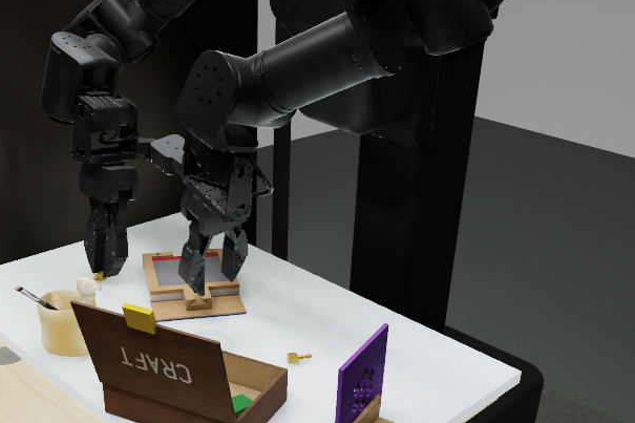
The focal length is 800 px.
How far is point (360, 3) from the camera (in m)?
0.821
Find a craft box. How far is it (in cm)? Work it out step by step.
Pixel: (198, 404)
Endpoints: (87, 347), (278, 410)
Apparent size = sqrt((278 - 87)^2 + (410 - 347)^2) = 201 px
Physical size ≈ 25.0 cm
Distance from the camera = focal length * physical size / apparent size = 800 * 25.0 / 201 = 99.5 cm
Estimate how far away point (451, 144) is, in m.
1.520
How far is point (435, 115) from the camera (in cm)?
144.4
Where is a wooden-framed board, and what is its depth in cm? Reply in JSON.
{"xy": [223, 302], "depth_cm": 128.7}
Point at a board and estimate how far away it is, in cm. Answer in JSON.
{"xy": [374, 350], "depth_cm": 96.4}
